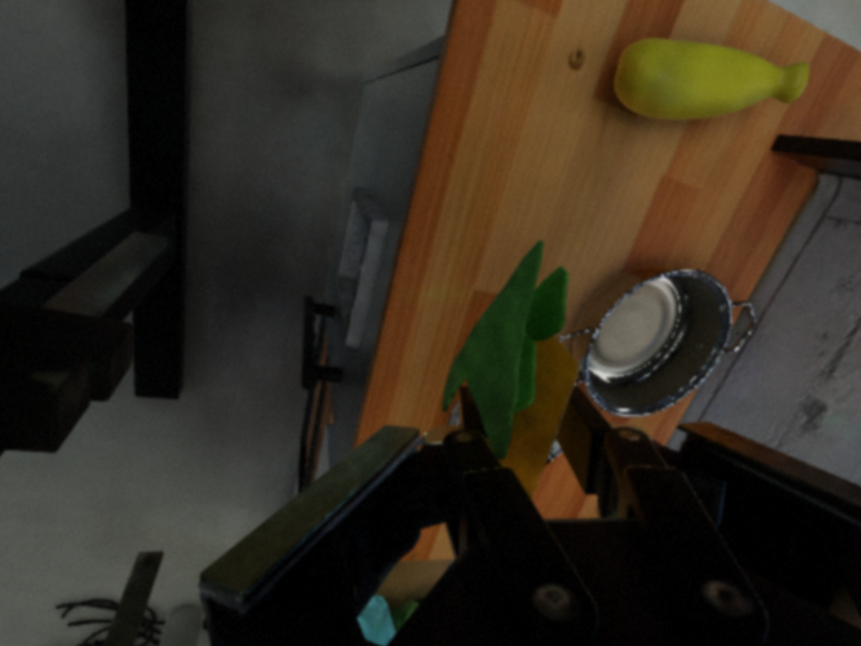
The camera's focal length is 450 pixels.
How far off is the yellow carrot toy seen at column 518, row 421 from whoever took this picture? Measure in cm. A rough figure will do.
14
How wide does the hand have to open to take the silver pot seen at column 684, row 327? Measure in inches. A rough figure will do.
4
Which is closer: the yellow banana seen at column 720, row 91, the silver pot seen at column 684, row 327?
yellow banana
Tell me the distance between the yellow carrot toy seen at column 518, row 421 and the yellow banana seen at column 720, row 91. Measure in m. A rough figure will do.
0.19
